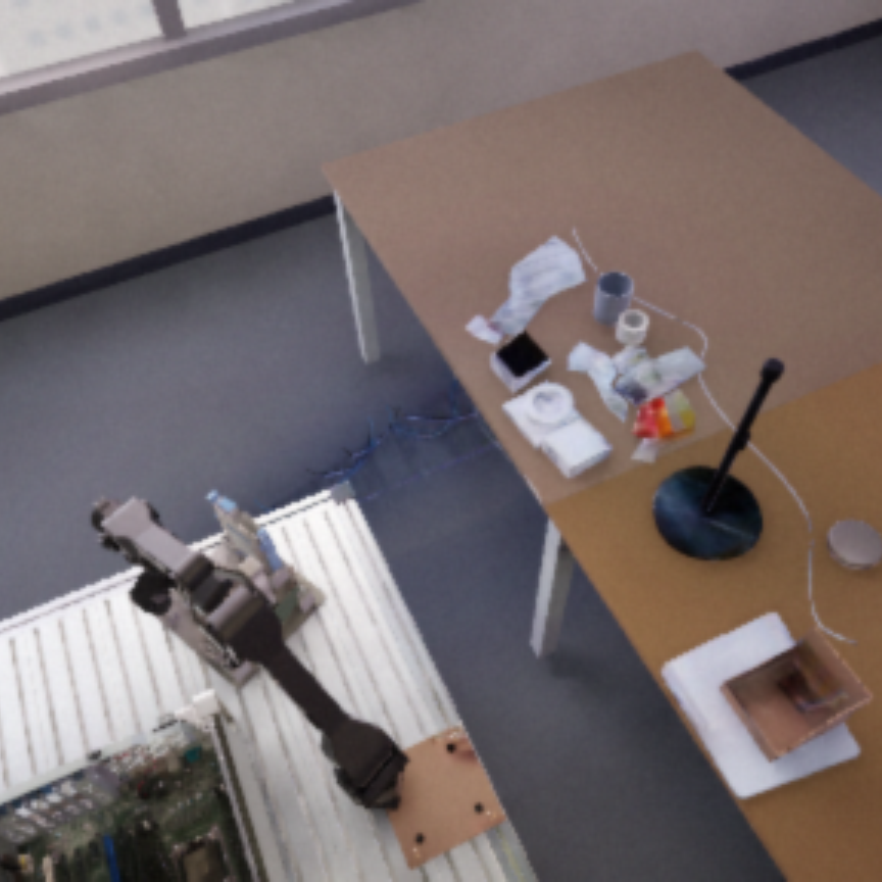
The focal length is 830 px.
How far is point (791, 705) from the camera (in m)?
1.345
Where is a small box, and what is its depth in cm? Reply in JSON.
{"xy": [586, 448], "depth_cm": 162.3}
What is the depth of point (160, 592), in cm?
127.3
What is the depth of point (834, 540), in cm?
150.3
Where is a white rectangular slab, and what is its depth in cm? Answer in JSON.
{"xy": [699, 705], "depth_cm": 135.3}
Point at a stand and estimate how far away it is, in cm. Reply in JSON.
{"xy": [684, 512], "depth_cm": 154.8}
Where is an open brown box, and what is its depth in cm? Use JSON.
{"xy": [782, 715], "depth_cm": 133.7}
